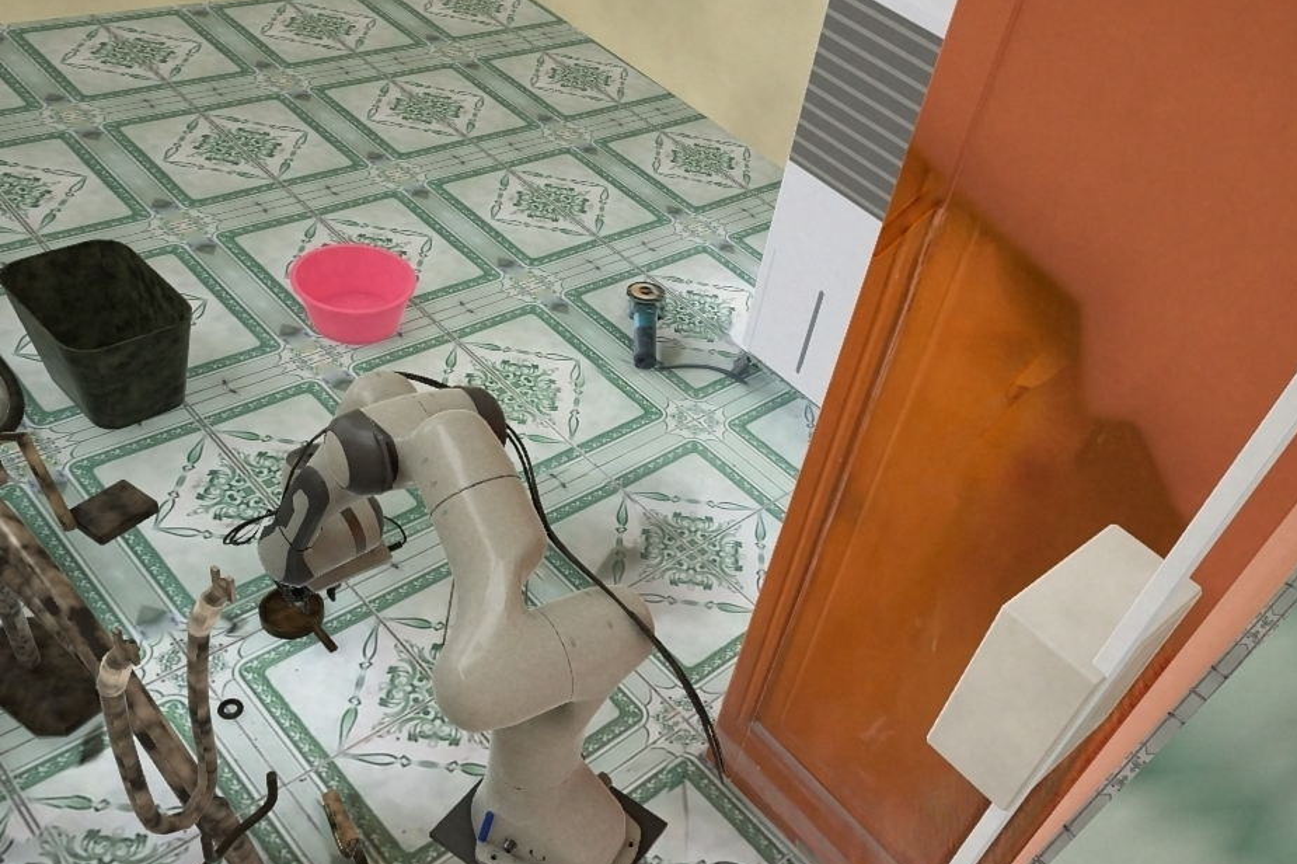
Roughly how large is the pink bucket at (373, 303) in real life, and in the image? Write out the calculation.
Real span ≈ 24.5 cm
Opposite edges: (297, 294), (411, 294)
Span in pixels = 411 − 297 = 114 px
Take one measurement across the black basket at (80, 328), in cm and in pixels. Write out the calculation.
Real span ≈ 38.2 cm
Opposite edges: (68, 245), (160, 415)
Span in pixels = √((160 − 68)² + (415 − 245)²) = 193 px
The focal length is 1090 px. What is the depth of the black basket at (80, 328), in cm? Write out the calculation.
Depth = focal length × real span ÷ span in pixels = 1090 × 38.2 ÷ 193 = 215.7 cm
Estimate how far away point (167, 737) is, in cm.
126.6
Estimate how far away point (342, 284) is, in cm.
261.8
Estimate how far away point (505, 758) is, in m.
1.265
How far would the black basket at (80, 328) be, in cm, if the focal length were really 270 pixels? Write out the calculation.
Depth = focal length × real span ÷ span in pixels = 270 × 38.2 ÷ 193 = 53.4 cm
